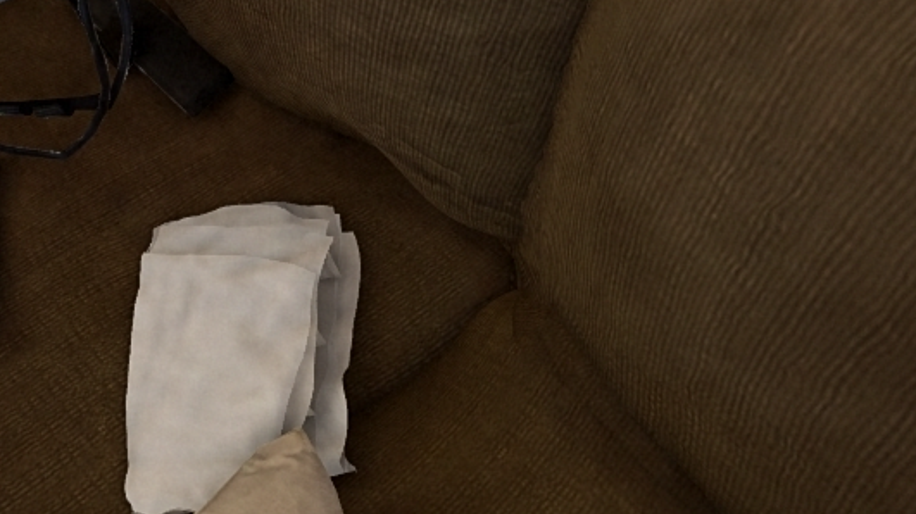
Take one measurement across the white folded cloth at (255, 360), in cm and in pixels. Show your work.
Real span ≈ 14.0 cm
Edges: (129, 358), (348, 362)
Span in the image = √((348 − 129)² + (362 − 358)²) = 219 px
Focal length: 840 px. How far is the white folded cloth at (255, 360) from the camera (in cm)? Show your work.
Distance from the camera = focal length × real span / span in the image = 840 × 14.0 / 219 = 53.7 cm
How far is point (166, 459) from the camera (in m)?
0.49
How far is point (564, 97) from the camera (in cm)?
42.1
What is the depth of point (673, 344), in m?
0.38
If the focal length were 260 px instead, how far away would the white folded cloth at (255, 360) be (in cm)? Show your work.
Distance from the camera = focal length × real span / span in the image = 260 × 14.0 / 219 = 16.6 cm
